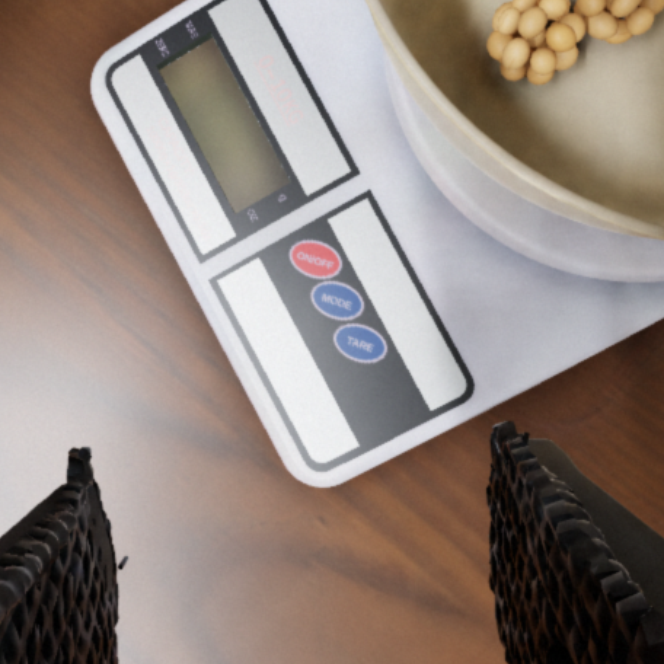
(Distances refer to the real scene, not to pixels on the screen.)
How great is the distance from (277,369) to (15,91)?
5.05 inches

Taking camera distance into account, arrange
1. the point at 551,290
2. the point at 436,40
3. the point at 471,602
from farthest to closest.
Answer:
the point at 471,602 → the point at 551,290 → the point at 436,40

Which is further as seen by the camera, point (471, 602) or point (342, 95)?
point (471, 602)

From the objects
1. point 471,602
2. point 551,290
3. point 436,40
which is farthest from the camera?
point 471,602

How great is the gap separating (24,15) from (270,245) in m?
0.117

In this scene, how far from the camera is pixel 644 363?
250 millimetres

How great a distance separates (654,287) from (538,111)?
2.46 inches

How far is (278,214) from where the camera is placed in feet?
0.758

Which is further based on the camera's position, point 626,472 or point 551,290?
point 626,472

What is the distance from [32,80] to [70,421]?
11.4 centimetres

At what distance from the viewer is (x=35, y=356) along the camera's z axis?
249 millimetres

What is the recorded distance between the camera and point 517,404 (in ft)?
0.818

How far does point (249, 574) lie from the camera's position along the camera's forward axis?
0.248 meters

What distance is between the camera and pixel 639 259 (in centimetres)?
21.3

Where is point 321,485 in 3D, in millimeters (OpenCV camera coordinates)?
(-3, 47, 235)

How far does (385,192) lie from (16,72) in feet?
0.428

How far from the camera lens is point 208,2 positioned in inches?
9.08

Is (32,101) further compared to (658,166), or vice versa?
(32,101)

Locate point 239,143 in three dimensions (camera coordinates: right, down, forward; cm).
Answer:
(-2.9, -5.8, 23.6)

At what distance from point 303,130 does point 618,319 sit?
10.7cm

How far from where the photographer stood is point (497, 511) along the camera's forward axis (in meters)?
0.091

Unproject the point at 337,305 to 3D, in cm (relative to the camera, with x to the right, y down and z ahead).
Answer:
(0.1, -0.8, 23.0)

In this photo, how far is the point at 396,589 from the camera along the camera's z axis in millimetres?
248
